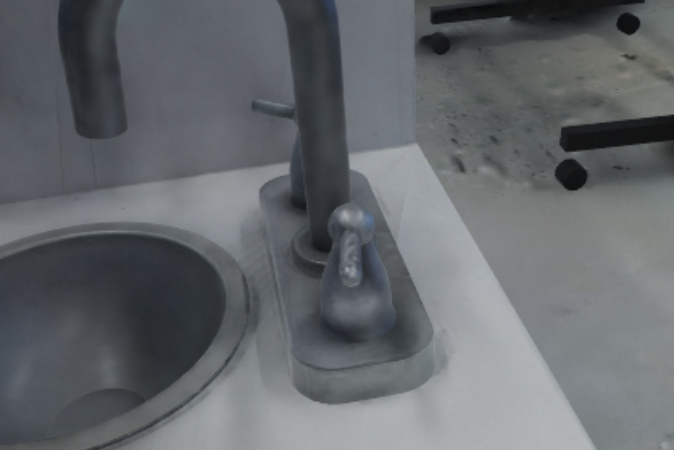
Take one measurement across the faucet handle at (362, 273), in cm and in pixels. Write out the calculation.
Physical span ≈ 2.4 cm
Edge pixels: (322, 273), (386, 273)
Apparent span = 386 - 322 = 64 px
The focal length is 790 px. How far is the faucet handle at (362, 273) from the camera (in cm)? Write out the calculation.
Distance from the camera = focal length × physical span / apparent span = 790 × 2.4 / 64 = 29.6 cm
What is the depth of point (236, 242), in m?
0.391
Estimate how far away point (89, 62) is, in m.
0.270
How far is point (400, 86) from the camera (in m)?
0.443
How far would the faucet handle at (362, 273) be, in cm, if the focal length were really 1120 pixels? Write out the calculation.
Distance from the camera = focal length × physical span / apparent span = 1120 × 2.4 / 64 = 42.0 cm
